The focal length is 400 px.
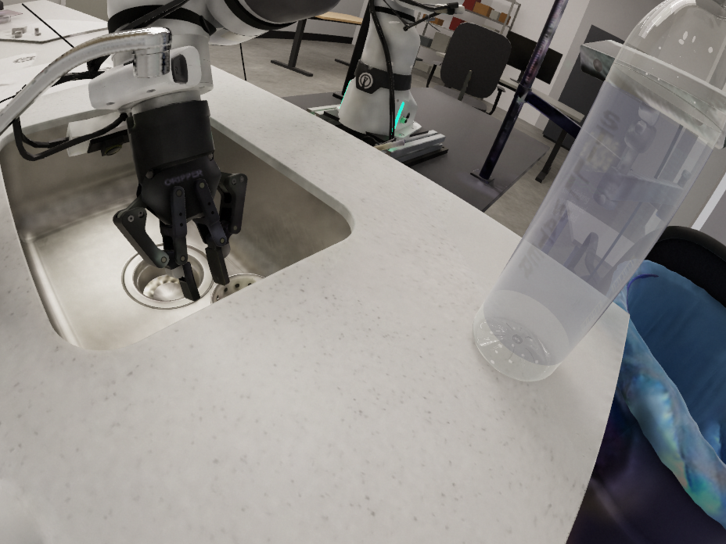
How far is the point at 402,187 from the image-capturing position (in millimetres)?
430

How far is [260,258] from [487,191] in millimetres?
594

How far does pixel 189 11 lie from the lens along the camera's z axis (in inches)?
9.81

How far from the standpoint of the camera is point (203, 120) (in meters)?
0.30

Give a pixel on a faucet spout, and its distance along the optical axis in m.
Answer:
(145, 62), 0.172 m

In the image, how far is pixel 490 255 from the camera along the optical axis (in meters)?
0.37

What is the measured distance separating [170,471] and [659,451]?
0.45 m

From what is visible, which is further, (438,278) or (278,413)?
(438,278)

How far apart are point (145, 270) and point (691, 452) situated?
670 millimetres

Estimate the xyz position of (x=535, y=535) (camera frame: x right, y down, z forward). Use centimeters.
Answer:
(9.1, 14.2, 16.6)

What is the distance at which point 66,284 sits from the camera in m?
0.38

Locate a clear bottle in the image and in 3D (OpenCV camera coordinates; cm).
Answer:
(692, 91), at (14.9, -8.3, 12.4)

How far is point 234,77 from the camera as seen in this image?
24.13 inches

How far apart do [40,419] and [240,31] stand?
1.108ft

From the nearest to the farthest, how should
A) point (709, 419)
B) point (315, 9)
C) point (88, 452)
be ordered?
point (88, 452)
point (315, 9)
point (709, 419)

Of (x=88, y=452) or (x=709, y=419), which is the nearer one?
(x=88, y=452)

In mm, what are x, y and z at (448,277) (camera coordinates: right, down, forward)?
(71, 4, 325)

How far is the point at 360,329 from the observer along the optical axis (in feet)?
0.83

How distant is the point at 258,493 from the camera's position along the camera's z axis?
158 mm
